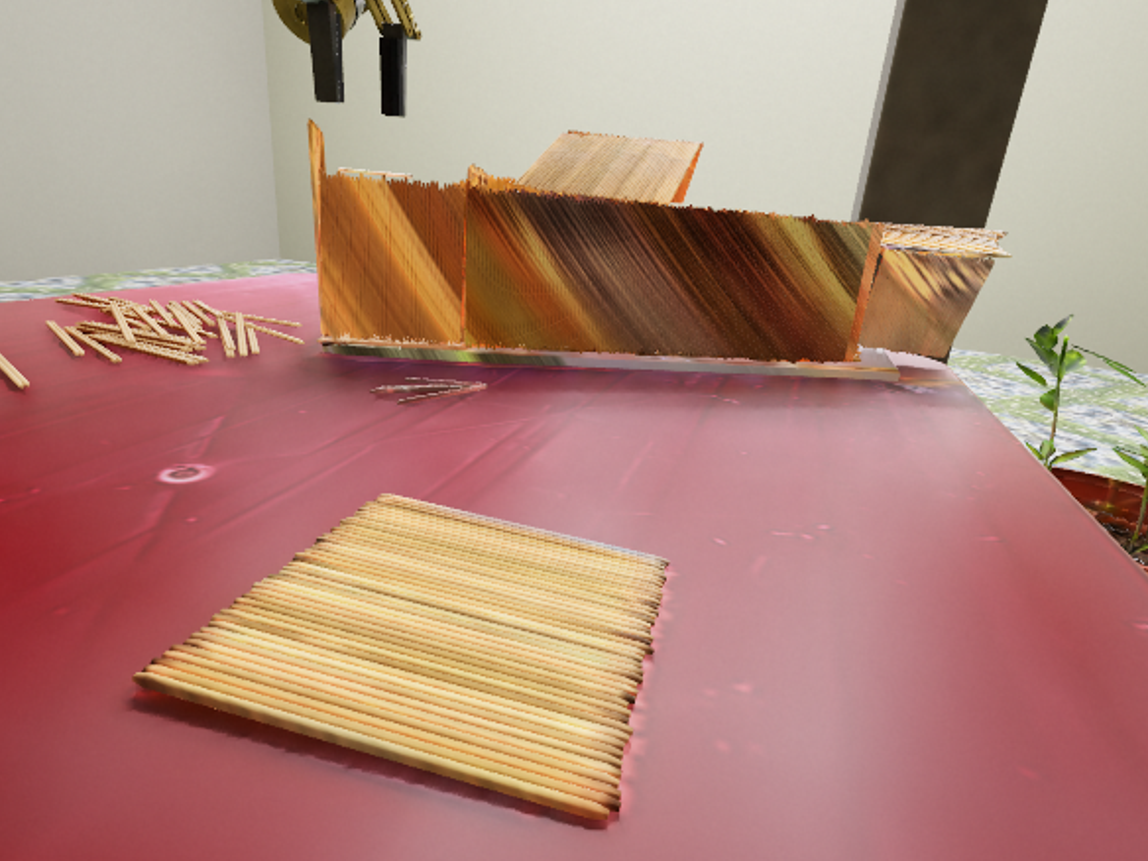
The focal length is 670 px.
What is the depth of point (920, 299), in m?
0.33
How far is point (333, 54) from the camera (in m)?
0.56
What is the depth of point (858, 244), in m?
0.29
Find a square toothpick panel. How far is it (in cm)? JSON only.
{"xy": [437, 659], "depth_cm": 10.1}
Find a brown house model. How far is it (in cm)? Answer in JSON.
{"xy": [433, 260], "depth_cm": 26.5}
